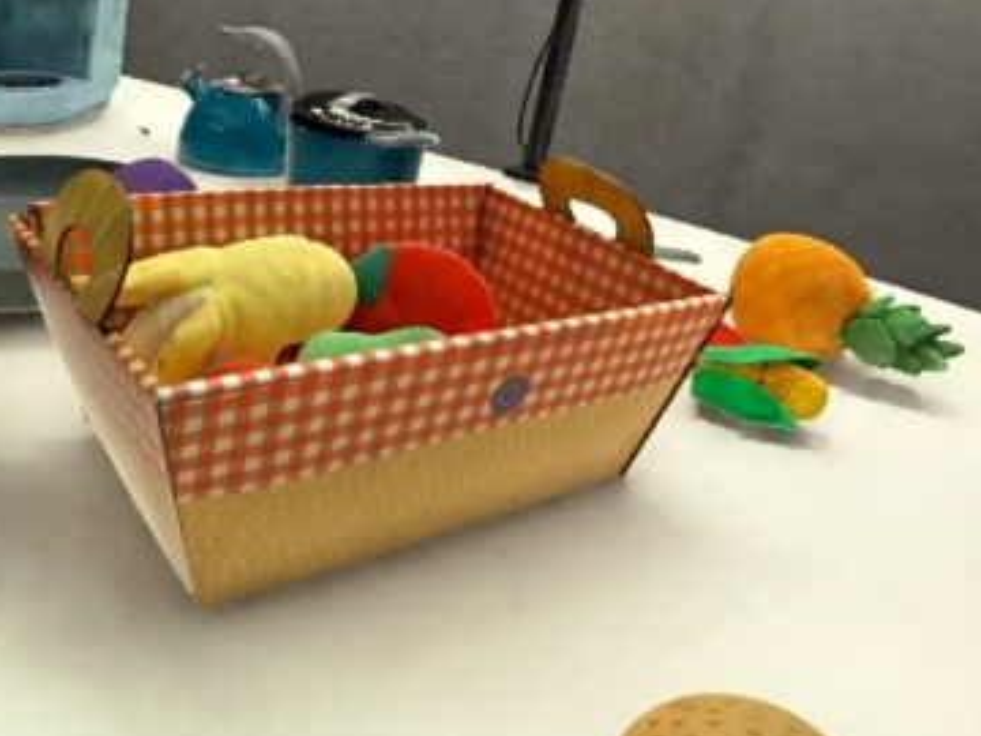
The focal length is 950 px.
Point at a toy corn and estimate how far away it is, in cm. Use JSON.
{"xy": [797, 393], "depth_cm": 51.9}
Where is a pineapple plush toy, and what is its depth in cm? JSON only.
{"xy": [821, 314], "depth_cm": 61.2}
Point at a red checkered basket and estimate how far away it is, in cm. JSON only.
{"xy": [617, 353], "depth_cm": 38.0}
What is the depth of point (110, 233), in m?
0.274
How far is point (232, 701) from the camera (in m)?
0.266
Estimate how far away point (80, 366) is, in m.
0.306
